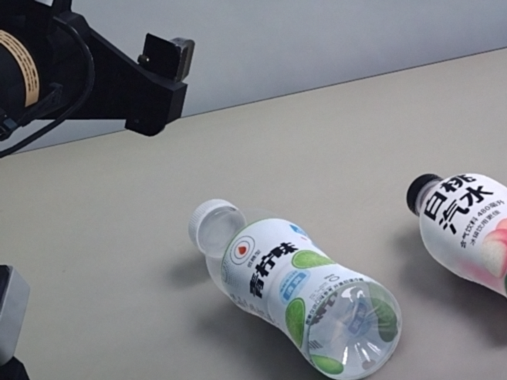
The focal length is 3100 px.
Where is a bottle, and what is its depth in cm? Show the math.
Position in the image: (355, 318)
Endpoints: (270, 322), (320, 250)
Size in the image = √((320 − 270)² + (322 − 250)²) = 88 px
Physical size ≈ 6.0 cm
Distance from the camera = focal length × physical size / size in the image = 3100 × 6.0 / 88 = 211.4 cm
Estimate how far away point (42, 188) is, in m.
2.424
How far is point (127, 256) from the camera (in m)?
2.296
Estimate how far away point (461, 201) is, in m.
2.053
